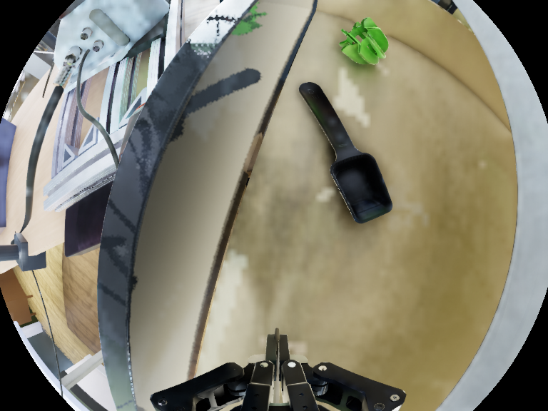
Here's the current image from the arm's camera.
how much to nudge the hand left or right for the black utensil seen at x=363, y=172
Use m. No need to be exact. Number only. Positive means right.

0.08

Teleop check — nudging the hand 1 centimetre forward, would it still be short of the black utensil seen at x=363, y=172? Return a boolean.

True

